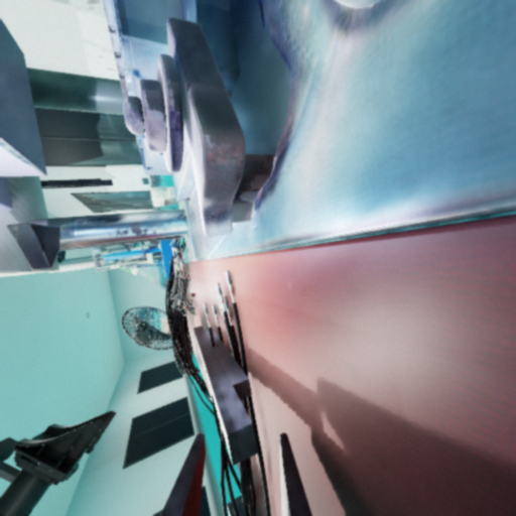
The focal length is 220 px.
the stepped round discs side relative to gripper (left/right)	left
fingertip approach offset of the stepped round discs (centimetres)	1.7
the black cable near column 263, row 477 forward separation from the fingertips along the gripper's axis (centimetres)	4.3
forward gap from the jaw tips along the gripper's axis to the point at column 216, row 307 (centimetres)	14.1
